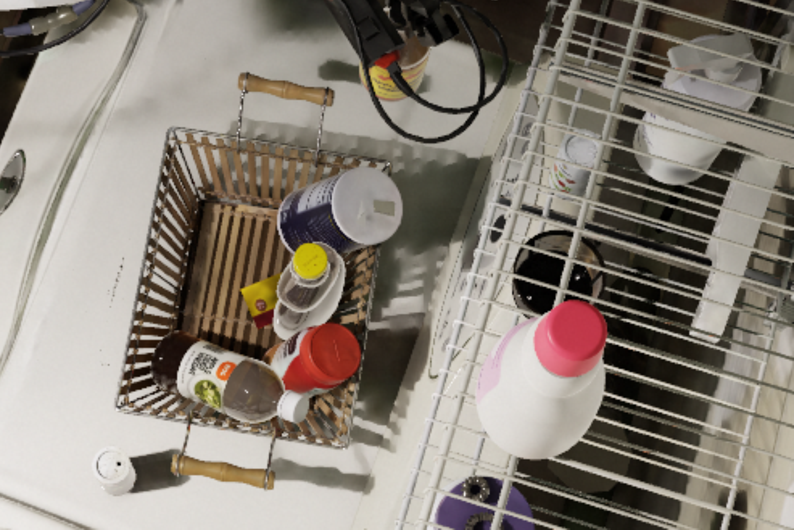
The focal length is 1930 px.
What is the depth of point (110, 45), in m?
2.322
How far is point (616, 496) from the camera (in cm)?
289.4
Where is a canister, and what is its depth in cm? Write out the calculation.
Pixel: (329, 205)
Edges: (328, 177), (350, 251)
Apparent size = √((350 − 328)² + (251 − 177)²) = 77 px
True size ≈ 8.3 cm
Depth = focal length × true size ÷ apparent size = 1930 × 8.3 ÷ 77 = 208.0 cm
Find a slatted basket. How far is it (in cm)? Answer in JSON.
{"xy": [218, 274], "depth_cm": 220.0}
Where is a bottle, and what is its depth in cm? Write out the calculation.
Pixel: (250, 390)
Edges: (207, 405), (228, 351)
Apparent size = √((228 − 207)² + (405 − 351)²) = 58 px
True size ≈ 6.3 cm
Depth = focal length × true size ÷ apparent size = 1930 × 6.3 ÷ 58 = 209.6 cm
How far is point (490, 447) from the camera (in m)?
2.061
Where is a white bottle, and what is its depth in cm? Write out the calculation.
Pixel: (514, 400)
Edges: (478, 376), (605, 381)
Apparent size = √((605 − 478)² + (381 − 376)²) = 127 px
True size ≈ 9.6 cm
Depth = focal length × true size ÷ apparent size = 1930 × 9.6 ÷ 127 = 145.9 cm
